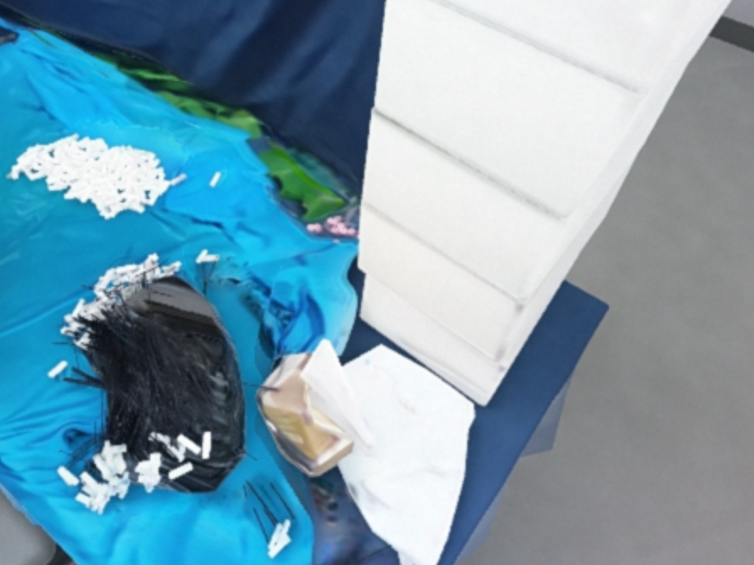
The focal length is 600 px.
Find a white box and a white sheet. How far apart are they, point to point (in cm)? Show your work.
White box: pixel (449, 96), depth ~ 52.3 cm
White sheet: pixel (393, 402), depth ~ 79.4 cm
Gap across the image ~ 31.9 cm
Depth gap = 79.4 - 52.3 = 27.1 cm
Straight-line distance = sqrt(gap across the image**2 + depth gap**2) = sqrt(31.9**2 + 27.1**2) = 41.9 cm
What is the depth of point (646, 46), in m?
0.387
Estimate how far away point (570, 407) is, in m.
1.622
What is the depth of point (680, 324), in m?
1.773
